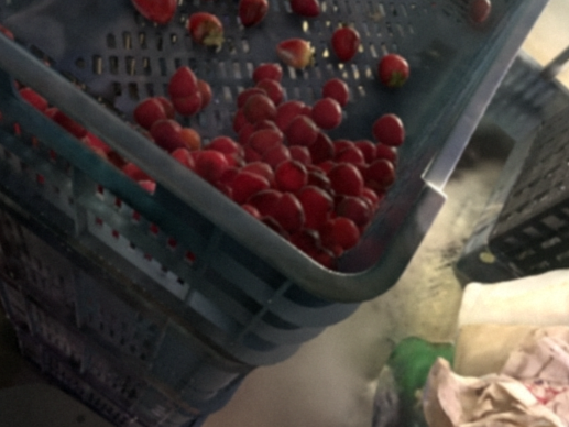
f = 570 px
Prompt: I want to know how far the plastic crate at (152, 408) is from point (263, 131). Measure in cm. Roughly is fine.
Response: 55

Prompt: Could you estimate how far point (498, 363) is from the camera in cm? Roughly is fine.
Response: 103

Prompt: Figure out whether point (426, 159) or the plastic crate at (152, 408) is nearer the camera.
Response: point (426, 159)

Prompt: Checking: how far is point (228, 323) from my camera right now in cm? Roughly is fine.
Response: 43

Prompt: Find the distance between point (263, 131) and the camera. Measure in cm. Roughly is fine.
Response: 49

